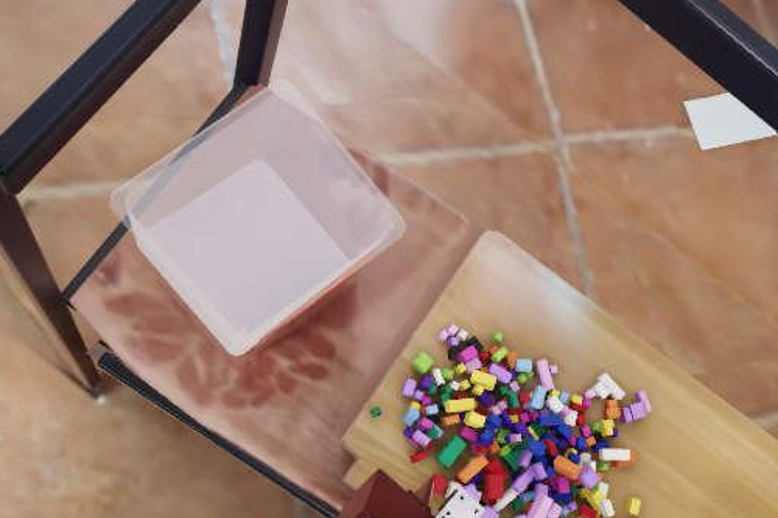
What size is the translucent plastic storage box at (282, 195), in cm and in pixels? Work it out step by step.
Actual size ≈ 20.5 cm
Edge pixels: (168, 282), (345, 149)
Size in pixels = √((345 − 168)² + (282 − 149)²) = 221 px
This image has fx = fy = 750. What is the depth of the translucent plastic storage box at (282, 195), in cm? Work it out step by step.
Depth = focal length × actual size ÷ size in pixels = 750 × 20.5 ÷ 221 = 69.6 cm
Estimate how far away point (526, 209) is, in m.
1.403
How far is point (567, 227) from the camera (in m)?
1.420
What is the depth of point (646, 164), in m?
1.496
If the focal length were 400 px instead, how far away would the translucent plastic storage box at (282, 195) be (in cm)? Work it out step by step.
Depth = focal length × actual size ÷ size in pixels = 400 × 20.5 ÷ 221 = 37.1 cm
